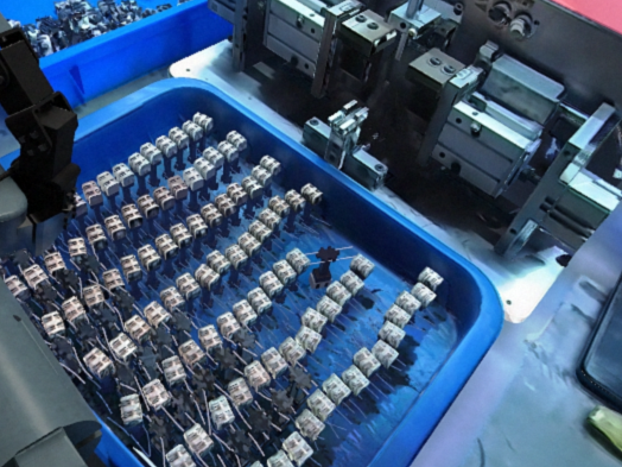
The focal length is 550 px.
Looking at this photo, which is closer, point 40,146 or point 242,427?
point 40,146

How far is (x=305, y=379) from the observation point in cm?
39.3

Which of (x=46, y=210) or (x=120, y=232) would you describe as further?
(x=120, y=232)

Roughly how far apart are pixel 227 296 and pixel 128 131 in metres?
0.193

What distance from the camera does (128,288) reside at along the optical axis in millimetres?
467

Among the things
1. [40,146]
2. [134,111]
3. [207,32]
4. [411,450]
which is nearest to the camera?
[40,146]

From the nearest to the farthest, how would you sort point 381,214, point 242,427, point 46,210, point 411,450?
1. point 46,210
2. point 411,450
3. point 242,427
4. point 381,214

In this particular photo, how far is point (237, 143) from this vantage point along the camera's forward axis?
528 millimetres

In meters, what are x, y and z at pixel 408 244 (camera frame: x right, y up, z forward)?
(0.085, -0.009, 0.483)

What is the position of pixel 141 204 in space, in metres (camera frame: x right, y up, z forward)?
(-0.145, 0.024, 0.465)

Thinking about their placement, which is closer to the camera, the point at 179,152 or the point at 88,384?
the point at 88,384

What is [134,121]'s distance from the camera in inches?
20.70

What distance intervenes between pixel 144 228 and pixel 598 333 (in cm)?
42.3

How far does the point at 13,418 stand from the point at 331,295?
0.280 metres

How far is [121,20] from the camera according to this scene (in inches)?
26.51

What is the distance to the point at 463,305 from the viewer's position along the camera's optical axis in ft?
1.551

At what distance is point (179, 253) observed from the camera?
0.474 meters

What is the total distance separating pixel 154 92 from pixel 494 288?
36.0cm

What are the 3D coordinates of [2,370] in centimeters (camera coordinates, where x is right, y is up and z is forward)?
(-11.4, -5.1, 20.2)

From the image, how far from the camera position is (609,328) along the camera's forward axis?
1.679ft

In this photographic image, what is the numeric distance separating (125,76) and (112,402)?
0.380 metres

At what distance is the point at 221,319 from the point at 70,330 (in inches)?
5.06

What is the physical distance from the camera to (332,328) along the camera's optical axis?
0.475m
